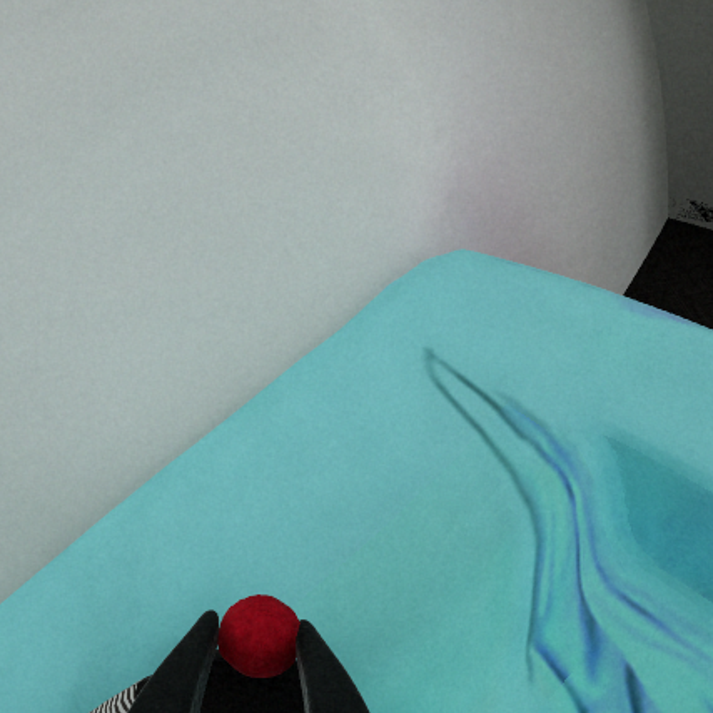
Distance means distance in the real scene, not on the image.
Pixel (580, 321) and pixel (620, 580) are 0.275 m apart.
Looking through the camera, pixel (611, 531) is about 0.416 m away.
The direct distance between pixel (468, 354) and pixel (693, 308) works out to 1.253 m.
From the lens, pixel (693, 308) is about 1.234 m away.
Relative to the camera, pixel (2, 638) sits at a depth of 0.320 m.
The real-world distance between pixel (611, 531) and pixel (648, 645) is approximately 0.130 m.
